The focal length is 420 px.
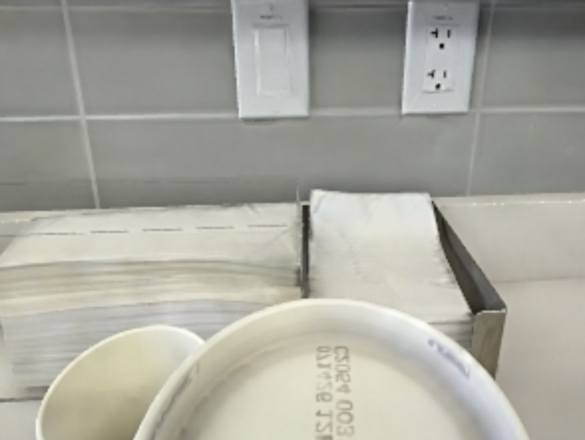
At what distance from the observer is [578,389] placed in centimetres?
38.0

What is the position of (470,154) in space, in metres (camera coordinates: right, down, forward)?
(0.197, -0.079, 0.432)

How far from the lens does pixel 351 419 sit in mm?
84

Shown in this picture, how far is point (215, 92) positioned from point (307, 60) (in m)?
0.096

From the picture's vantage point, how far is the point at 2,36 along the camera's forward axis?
37.2 centimetres

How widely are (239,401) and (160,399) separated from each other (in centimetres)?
1.6

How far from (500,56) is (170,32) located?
1.068 feet

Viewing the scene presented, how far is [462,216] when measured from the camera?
0.453 m

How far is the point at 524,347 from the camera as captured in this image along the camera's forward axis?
42.0cm

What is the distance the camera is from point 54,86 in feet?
1.297

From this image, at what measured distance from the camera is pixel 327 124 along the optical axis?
0.414 metres

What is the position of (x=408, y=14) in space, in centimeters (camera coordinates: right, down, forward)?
(11.4, -20.0, 35.4)

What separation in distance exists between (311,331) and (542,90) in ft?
1.393

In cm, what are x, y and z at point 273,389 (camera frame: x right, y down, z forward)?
(-0.2, 2.9, 9.0)

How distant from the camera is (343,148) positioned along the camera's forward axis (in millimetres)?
428

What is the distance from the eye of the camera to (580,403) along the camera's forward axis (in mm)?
370
